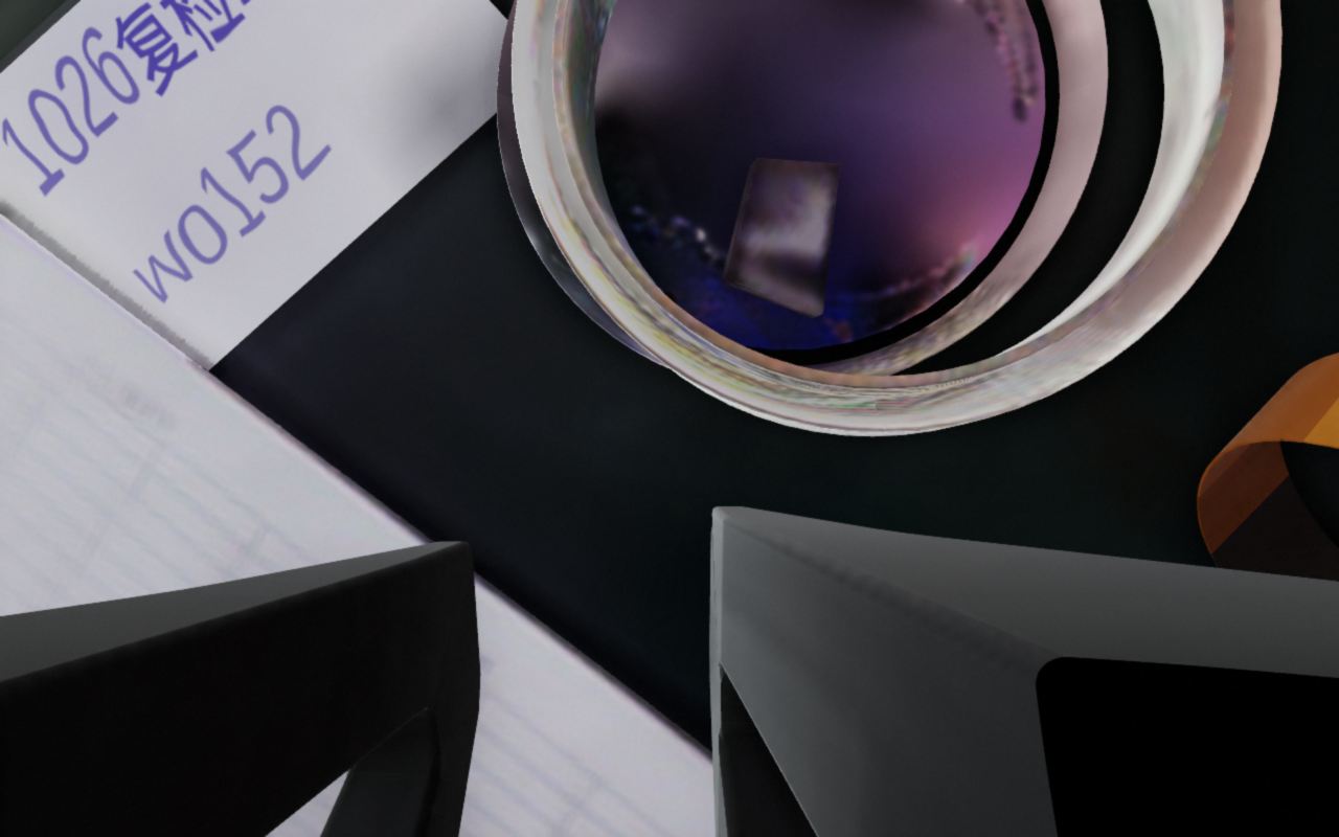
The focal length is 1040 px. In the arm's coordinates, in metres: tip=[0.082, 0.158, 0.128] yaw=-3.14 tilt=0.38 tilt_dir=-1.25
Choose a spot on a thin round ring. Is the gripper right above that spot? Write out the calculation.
Thin round ring: pixel (1079, 130)
Where the gripper would land: (688, 532)
Gap right in the image ≈ 0.055 m
Gap up in the image ≈ 0.057 m
Image right, in the arm's axes = (cos(yaw), sin(yaw)) = (cos(-3.14), sin(-3.14)) = (-1.000, -0.002)
Image up, in the arm's axes = (-sin(yaw), cos(yaw)) = (0.002, -1.000)
Move = gap right × image right + gap up × image up = 0.055 × (-1.000, -0.002) + 0.057 × (0.002, -1.000) = (-0.055, -0.057) m
Target = tip + move = (0.082, 0.158) + (-0.055, -0.057) = (0.027, 0.101) m
Length of the move = √((-0.055)² + (-0.057)²) = 0.079 m
Lined up (within 0.02 m)? 0.079 ≥ 0.02, so no
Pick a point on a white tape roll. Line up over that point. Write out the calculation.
White tape roll: pixel (1240, 80)
Where the gripper would land: (688, 532)
Gap right in the image ≈ 0.069 m
Gap up in the image ≈ 0.057 m
Image right, in the arm's axes = (cos(yaw), sin(yaw)) = (cos(-3.14), sin(-3.14)) = (-1.000, -0.002)
Image up, in the arm's axes = (-sin(yaw), cos(yaw)) = (0.002, -1.000)
Move = gap right × image right + gap up × image up = 0.069 × (-1.000, -0.002) + 0.057 × (0.002, -1.000) = (-0.069, -0.057) m
Target = tip + move = (0.082, 0.158) + (-0.069, -0.057) = (0.013, 0.101) m
Length of the move = √((-0.069)² + (-0.057)²) = 0.089 m
Lined up before moving (within 0.02 m)? 0.089 ≥ 0.02, so no
